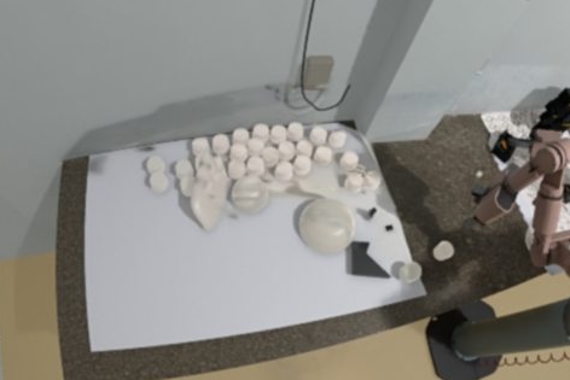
- What would you say the width of the round off-white container at (254, 200) is in mm?
- About 97 millimeters.
